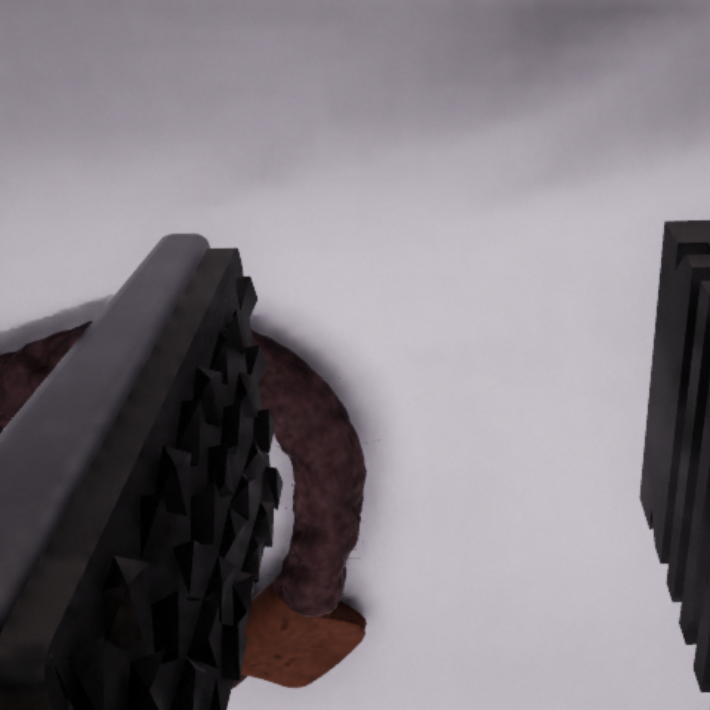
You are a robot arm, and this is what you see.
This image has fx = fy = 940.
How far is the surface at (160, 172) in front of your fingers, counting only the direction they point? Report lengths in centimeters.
Approx. 5.1 centimeters.
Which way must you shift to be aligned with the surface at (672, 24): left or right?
Right.
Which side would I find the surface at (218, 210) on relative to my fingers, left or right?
Left.
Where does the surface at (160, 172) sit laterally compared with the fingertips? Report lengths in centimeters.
Left by 3.6 centimeters.
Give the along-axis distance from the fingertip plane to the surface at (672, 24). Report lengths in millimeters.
Approx. 53 millimeters.
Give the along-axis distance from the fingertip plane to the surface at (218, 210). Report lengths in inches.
Approx. 2.0 inches.
